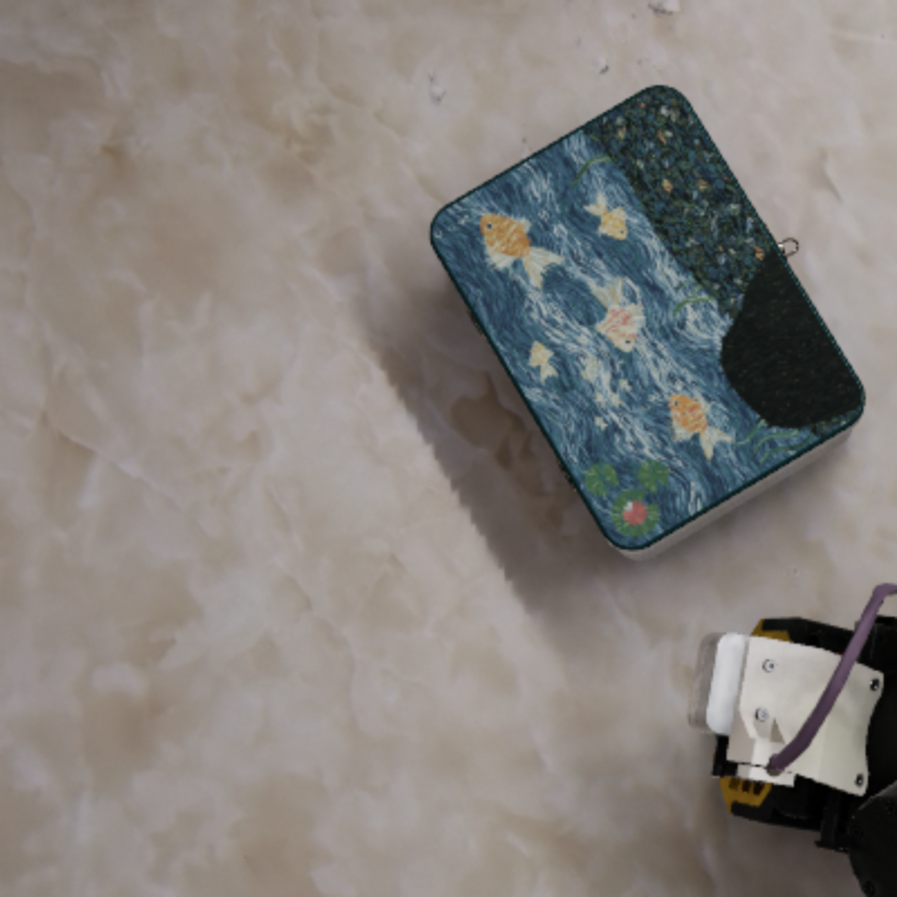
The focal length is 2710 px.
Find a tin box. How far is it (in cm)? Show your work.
Pixel: (550, 270)
Edge pixels: (551, 142), (760, 493)
Size in pixels = sqrt((760 - 551)**2 + (493 - 142)**2) = 409 px
Real size ~ 17.9 cm
Depth = focal length * real size / size in pixels = 2710 * 17.9 / 409 = 118.6 cm
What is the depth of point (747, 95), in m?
1.26
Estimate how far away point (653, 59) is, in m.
1.26
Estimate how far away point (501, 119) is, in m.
1.26
